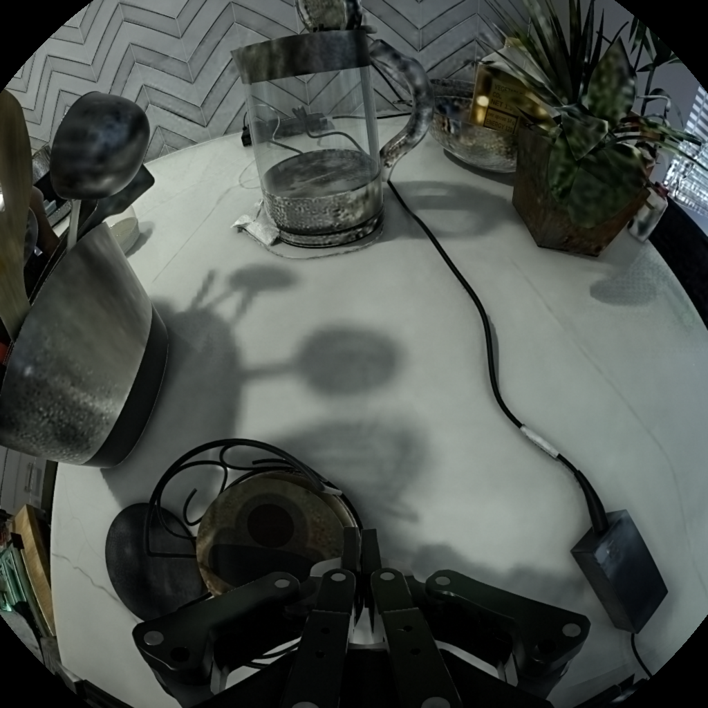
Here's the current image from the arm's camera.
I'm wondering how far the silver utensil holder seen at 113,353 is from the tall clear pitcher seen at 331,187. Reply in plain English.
Estimated: 25.3 centimeters.

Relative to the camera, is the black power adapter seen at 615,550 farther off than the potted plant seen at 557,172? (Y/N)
N.

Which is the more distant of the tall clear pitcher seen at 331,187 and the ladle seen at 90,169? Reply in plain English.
The tall clear pitcher, I'd say.

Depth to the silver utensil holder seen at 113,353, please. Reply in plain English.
Roughly 18.5 centimeters.

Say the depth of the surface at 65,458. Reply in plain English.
The camera is 15.2 centimeters from the surface at 65,458.

